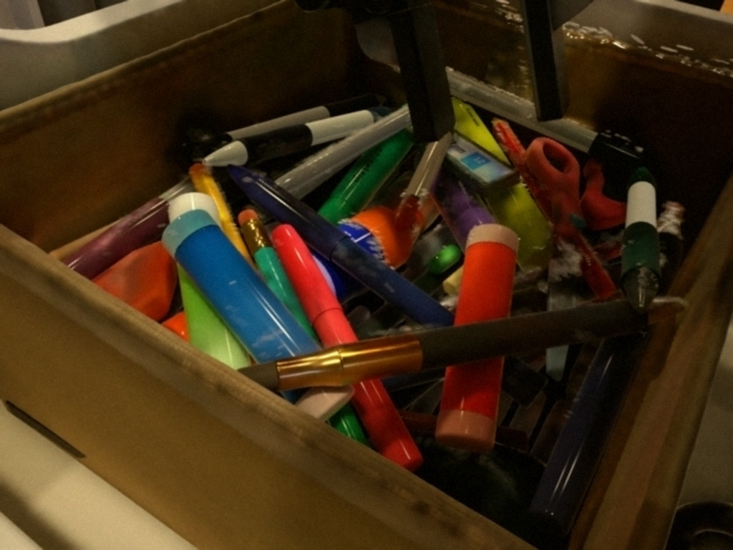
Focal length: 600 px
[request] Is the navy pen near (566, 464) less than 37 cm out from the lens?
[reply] yes
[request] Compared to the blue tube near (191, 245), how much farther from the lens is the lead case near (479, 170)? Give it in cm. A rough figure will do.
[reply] 9
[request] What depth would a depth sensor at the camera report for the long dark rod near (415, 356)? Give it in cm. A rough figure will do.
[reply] 15
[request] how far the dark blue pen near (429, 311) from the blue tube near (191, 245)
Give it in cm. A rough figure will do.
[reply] 8
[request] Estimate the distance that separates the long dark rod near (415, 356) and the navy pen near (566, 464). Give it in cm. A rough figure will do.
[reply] 5
